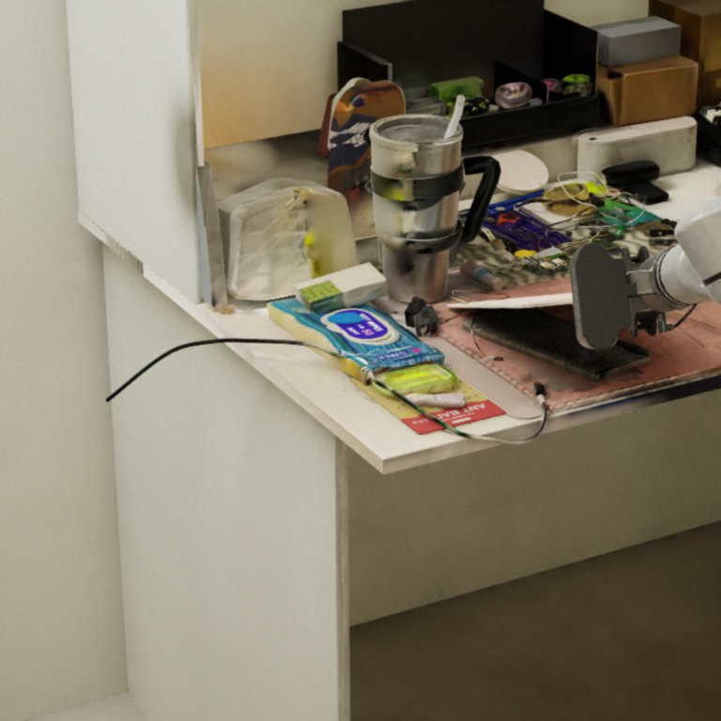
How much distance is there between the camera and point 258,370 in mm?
2447

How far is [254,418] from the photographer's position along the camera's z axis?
2565 mm

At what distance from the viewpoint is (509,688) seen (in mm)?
3197

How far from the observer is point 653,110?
9.776 ft

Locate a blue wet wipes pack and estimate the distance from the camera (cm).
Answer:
(395,343), 243.1 cm

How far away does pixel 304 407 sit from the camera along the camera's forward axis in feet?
7.732

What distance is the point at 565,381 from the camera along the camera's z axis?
236.3cm

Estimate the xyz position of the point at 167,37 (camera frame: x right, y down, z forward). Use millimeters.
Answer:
(-216, -362, 2486)

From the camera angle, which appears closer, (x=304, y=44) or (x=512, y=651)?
(x=304, y=44)

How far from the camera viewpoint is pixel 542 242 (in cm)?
272.4

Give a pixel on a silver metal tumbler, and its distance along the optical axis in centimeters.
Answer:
(408, 261), 254.4 centimeters

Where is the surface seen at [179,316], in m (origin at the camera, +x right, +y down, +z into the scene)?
(-0.221, -0.053, 2.710)

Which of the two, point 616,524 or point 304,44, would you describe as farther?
point 616,524

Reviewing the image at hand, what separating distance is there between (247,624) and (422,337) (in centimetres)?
47.0

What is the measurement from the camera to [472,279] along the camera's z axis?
2.626 m

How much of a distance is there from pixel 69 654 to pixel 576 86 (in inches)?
41.76

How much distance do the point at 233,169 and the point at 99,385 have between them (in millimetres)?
371

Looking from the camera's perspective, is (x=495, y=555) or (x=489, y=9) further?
(x=495, y=555)

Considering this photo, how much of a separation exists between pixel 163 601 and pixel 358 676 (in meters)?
0.390
